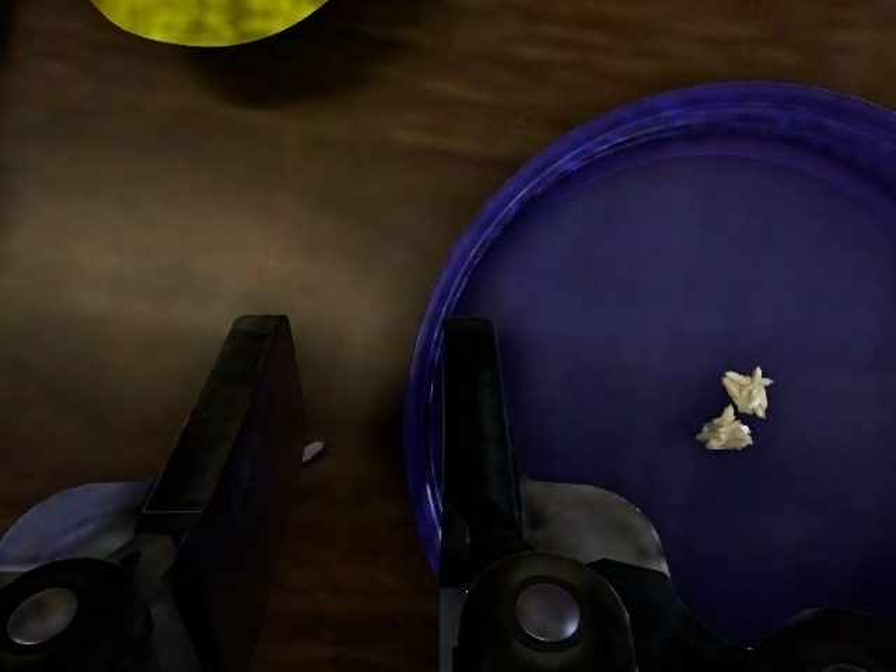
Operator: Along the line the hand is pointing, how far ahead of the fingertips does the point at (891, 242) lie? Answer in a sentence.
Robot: Looking down the gripper's axis, the fingertips are behind the point at (891, 242) by 2.2 cm.
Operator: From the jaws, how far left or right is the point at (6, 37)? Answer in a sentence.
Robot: Compared with the fingertips, the point at (6, 37) sits off to the side by 6.1 cm left.
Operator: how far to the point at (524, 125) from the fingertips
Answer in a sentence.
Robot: The distance from the fingertips to the point at (524, 125) is 4.8 cm.
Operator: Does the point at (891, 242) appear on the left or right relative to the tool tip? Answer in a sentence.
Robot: In the photo, the point at (891, 242) is found to the right of the gripper.
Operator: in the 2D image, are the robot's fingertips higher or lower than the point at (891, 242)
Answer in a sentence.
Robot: In the 2D image, the robot's fingertips appear lower than the point at (891, 242).
